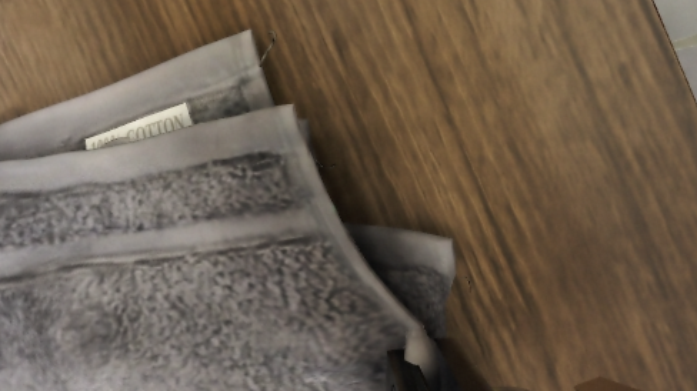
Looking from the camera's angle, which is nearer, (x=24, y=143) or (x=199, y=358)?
(x=199, y=358)

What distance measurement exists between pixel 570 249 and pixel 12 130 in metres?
0.18

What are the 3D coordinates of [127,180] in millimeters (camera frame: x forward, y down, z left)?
(164, -5, 66)

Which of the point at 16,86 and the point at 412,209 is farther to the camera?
the point at 16,86

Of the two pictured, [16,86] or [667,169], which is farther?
[16,86]

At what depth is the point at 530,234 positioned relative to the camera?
162mm

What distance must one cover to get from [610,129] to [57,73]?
0.17m

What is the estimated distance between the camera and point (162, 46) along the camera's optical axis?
0.17 m

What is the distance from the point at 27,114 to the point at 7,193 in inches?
1.17

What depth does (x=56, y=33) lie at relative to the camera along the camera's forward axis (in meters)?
0.18

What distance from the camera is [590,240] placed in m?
0.16

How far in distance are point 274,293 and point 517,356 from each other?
75mm

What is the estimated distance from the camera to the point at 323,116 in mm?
168

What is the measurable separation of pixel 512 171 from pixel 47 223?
5.55 inches

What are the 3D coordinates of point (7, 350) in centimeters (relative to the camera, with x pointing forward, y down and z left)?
(17.7, 4.9, 10.8)

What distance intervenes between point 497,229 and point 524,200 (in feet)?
0.04

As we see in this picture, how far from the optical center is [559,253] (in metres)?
0.16

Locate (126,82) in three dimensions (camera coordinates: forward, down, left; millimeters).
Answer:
(174, -36, 71)

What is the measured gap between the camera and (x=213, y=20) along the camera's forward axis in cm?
17.0

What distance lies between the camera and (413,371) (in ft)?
0.47

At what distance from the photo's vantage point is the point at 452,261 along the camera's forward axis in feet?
0.54
